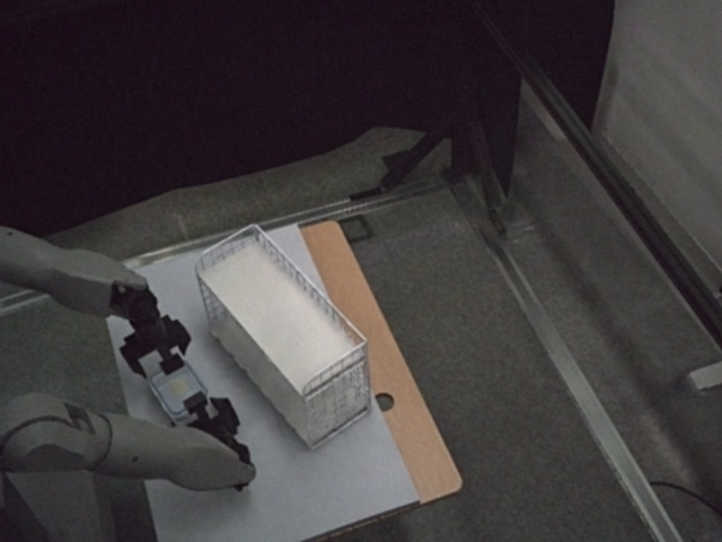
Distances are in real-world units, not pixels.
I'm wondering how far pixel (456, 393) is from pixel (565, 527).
0.50 meters
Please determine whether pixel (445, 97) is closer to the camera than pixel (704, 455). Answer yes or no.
no
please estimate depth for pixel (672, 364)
2.73 meters
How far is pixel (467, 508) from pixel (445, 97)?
1.35 meters
